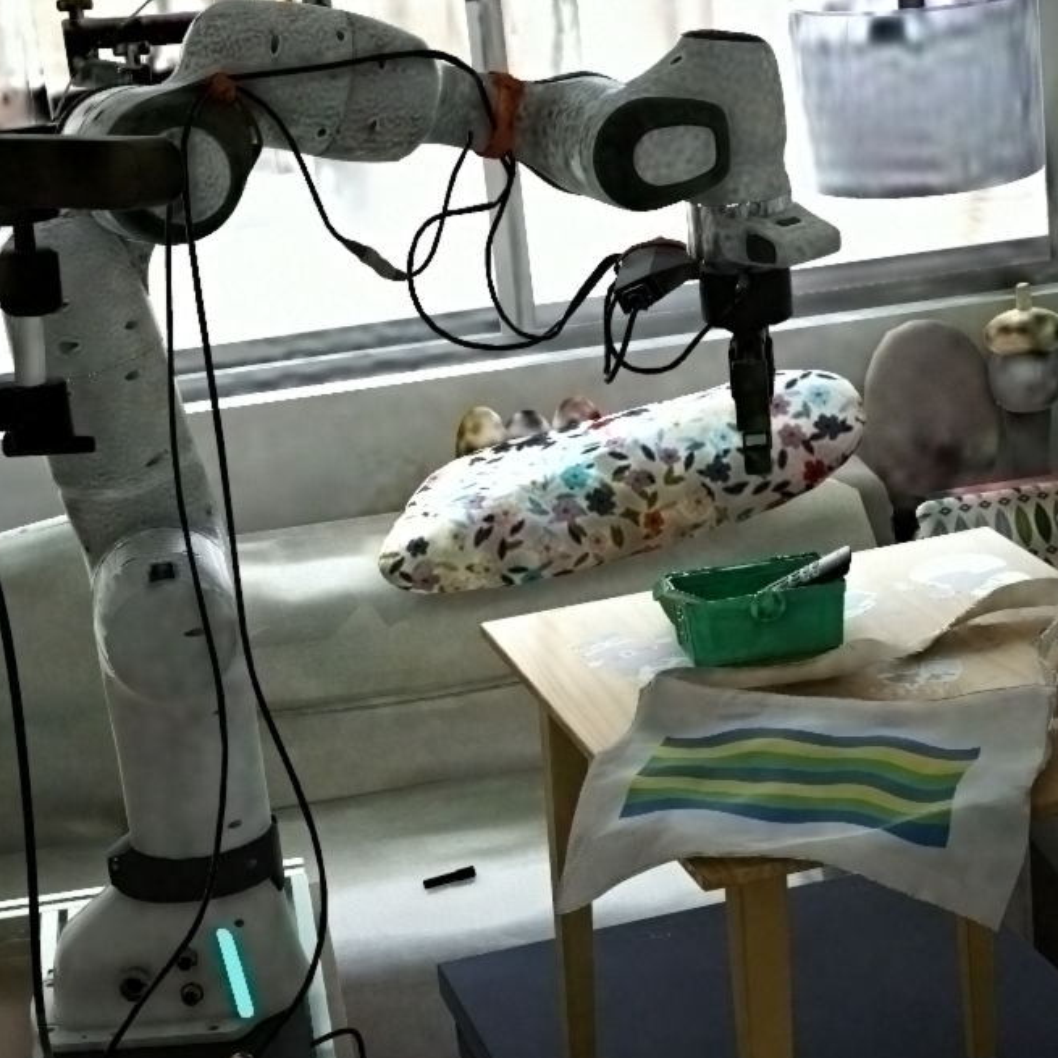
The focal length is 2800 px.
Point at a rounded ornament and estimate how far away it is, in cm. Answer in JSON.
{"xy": [1021, 336], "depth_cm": 402.9}
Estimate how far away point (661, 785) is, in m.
2.099
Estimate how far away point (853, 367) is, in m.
4.115
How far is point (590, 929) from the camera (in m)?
2.557
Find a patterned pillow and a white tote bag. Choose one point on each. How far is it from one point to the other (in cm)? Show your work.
Patterned pillow: at (561, 530), depth ≈ 371.4 cm
White tote bag: at (969, 764), depth ≈ 208.9 cm
Difference in the image plane ≈ 38.4 cm
Depth difference = 371.4 − 208.9 = 162.5 cm
Total distance = √(difference in the image plane² + depth difference²) = √(38.4² + 162.5²) = 167.0 cm
